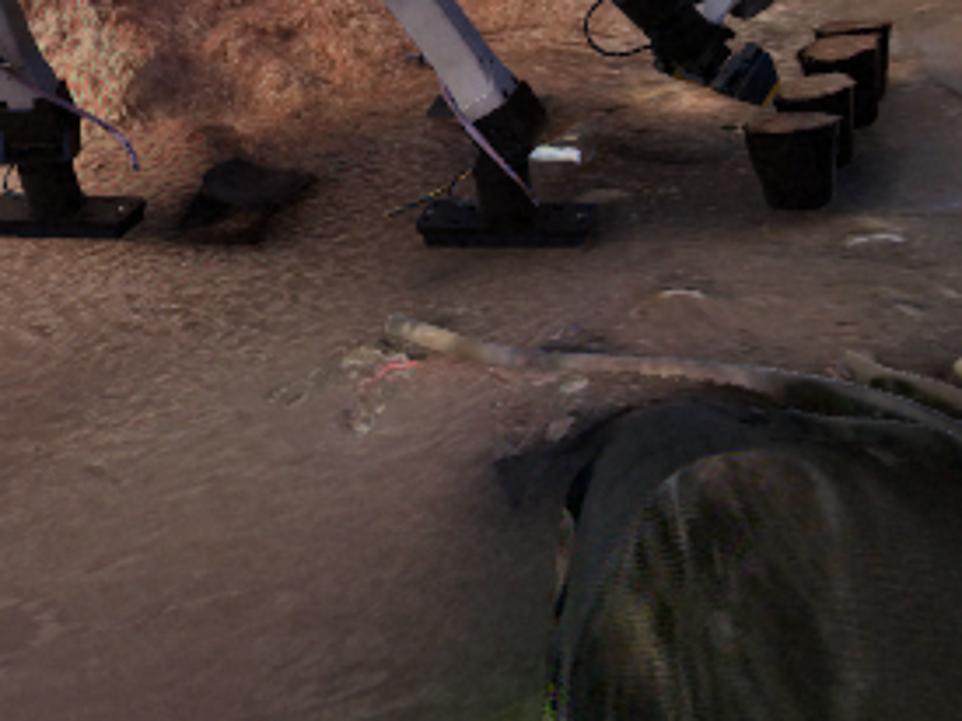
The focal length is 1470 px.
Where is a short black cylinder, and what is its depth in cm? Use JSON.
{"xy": [781, 141], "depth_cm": 164.0}
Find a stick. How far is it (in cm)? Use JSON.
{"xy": [858, 369], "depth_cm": 126.7}
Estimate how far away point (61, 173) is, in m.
1.723
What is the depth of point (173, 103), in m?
1.990
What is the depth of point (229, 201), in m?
1.787
